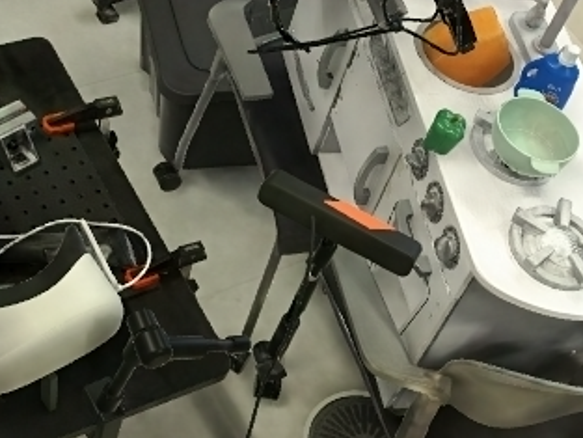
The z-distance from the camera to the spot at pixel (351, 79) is 1.89 metres.
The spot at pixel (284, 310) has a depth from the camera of 2.48 metres.
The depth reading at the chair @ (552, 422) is 1.92 metres.
